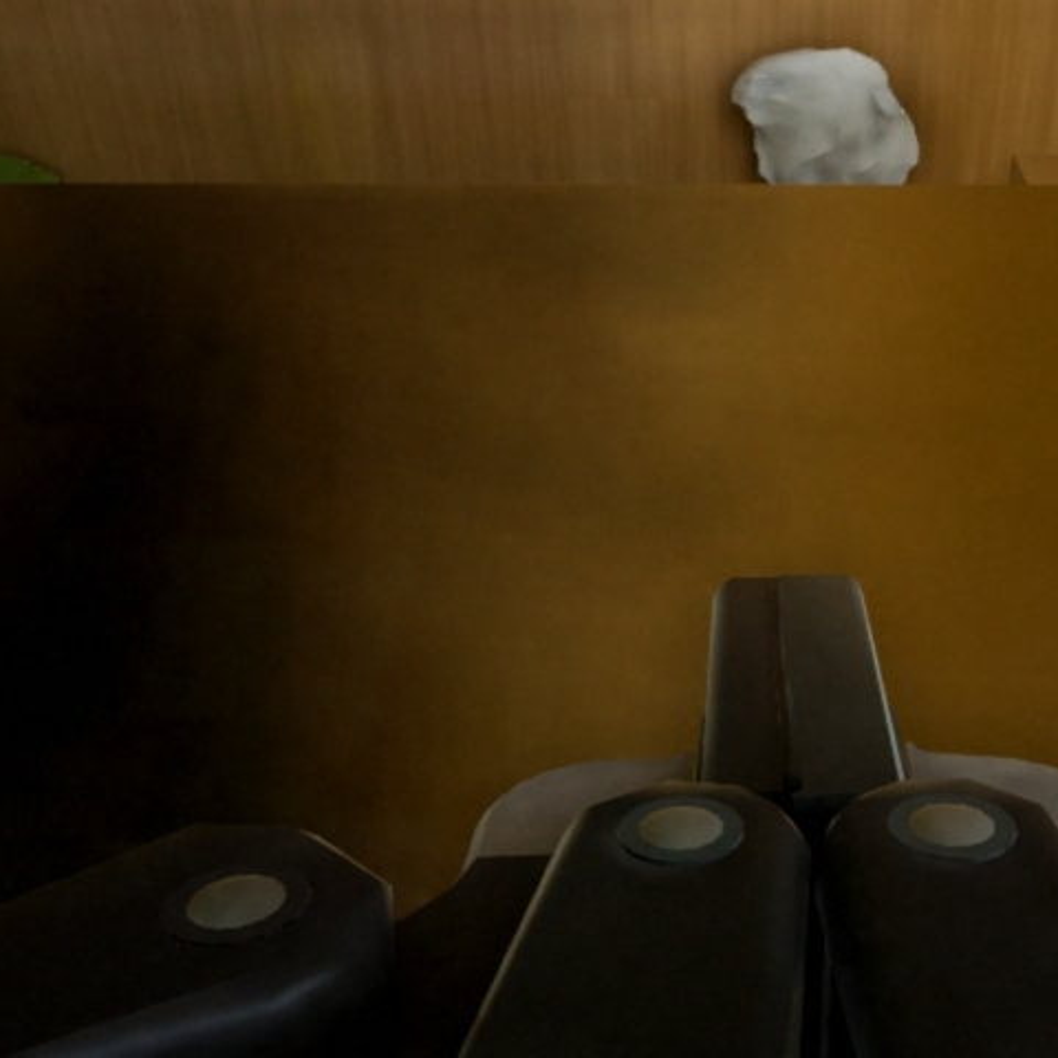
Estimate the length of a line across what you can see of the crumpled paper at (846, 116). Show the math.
True size ≈ 10.0 cm
Edge pixels: (745, 116), (907, 116)
Size in the image = 907 - 745 = 162 px
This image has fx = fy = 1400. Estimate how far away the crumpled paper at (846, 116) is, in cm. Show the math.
Distance from the camera = focal length * true size / size in the image = 1400 * 10.0 / 162 = 86.4 cm
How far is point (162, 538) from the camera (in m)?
0.145
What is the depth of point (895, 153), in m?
0.868
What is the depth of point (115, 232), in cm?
21.1
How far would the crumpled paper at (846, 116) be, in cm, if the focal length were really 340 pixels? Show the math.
Distance from the camera = focal length * true size / size in the image = 340 * 10.0 / 162 = 21.0 cm
